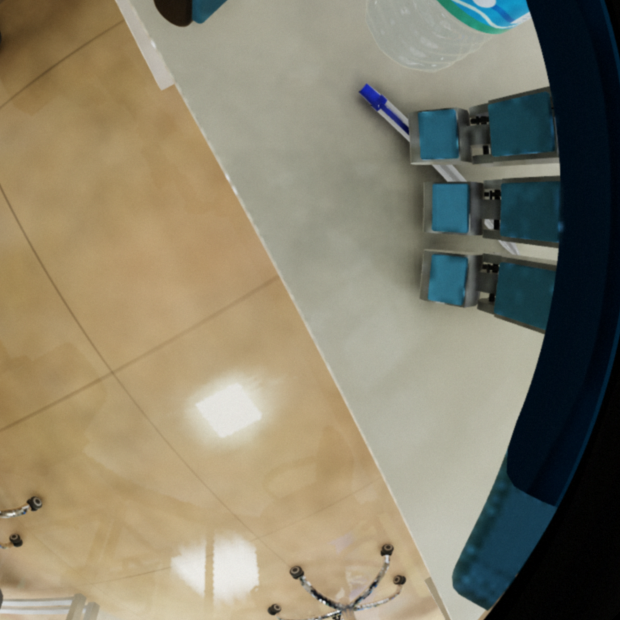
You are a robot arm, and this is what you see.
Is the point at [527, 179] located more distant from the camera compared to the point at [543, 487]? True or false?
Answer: true
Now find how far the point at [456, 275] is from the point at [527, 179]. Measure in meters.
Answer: 0.055 m
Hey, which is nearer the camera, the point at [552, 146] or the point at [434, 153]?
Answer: the point at [552, 146]
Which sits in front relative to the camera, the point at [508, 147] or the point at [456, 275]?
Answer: the point at [508, 147]
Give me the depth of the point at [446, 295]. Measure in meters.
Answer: 0.171 m
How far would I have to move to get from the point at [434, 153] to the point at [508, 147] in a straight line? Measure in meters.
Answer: 0.036 m
